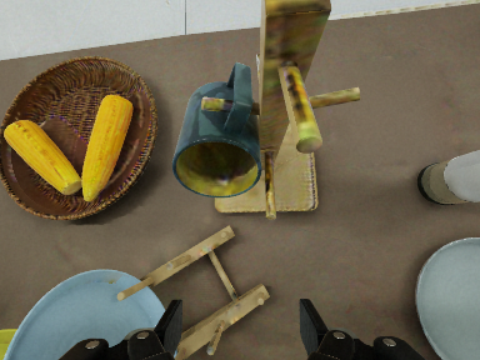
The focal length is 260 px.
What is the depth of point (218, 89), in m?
0.254
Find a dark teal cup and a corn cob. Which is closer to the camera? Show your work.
Dark teal cup: pixel (208, 156), depth ≈ 29.0 cm
Corn cob: pixel (45, 155), depth ≈ 40.8 cm
Comparison: 29.0 < 40.8
Closer to the camera: dark teal cup
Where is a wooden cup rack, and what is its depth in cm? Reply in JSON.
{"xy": [280, 101], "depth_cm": 17.1}
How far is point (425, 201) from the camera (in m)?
0.395
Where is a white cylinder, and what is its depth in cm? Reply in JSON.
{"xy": [441, 184], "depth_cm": 34.8}
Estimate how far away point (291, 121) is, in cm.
10.2
